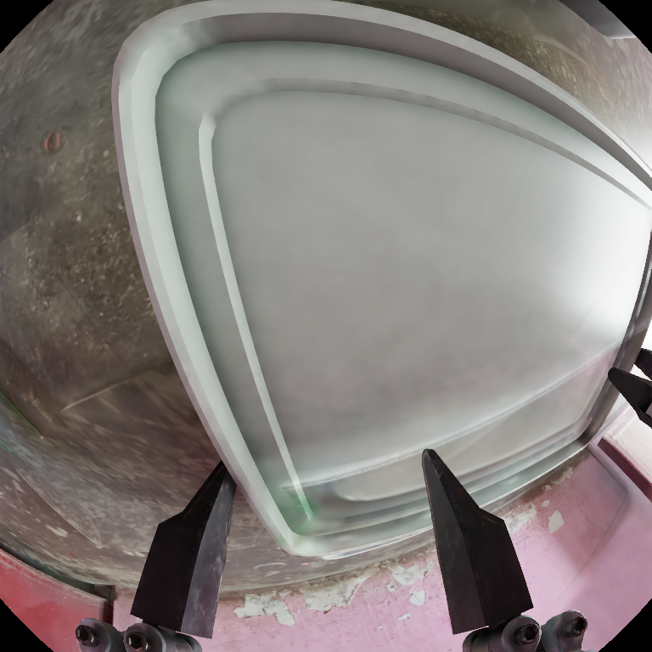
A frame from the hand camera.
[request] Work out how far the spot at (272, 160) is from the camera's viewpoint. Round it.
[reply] 0.05 metres.
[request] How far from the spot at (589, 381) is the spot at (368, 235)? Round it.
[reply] 0.19 metres.
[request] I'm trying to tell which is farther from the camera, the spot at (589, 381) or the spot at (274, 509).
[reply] The spot at (589, 381).
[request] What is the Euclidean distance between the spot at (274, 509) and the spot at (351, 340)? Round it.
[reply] 0.07 metres.
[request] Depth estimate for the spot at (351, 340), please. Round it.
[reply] 0.08 metres.
